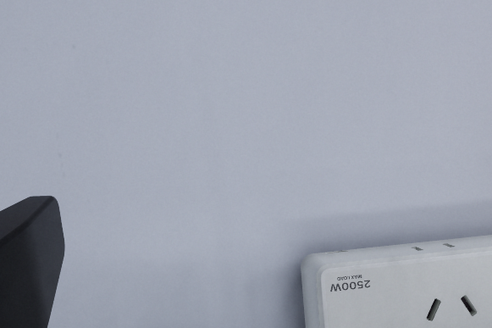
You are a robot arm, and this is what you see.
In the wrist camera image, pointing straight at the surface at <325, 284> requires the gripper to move down.
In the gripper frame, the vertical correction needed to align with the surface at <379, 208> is 7.8 centimeters down.
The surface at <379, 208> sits 28.1 centimeters from the camera.
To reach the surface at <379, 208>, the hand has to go right.
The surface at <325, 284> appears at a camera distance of 25.2 centimeters.
